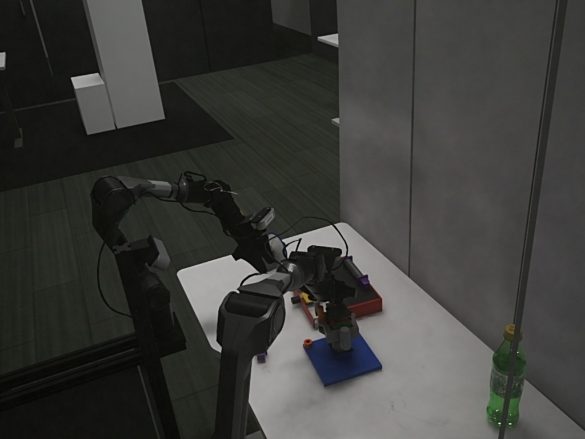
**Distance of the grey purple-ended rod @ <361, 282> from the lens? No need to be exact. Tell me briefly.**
About 5 feet.

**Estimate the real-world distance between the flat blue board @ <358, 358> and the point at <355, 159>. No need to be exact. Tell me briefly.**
~2 feet

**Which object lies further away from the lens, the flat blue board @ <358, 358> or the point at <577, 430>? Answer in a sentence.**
I'd go with the flat blue board @ <358, 358>.

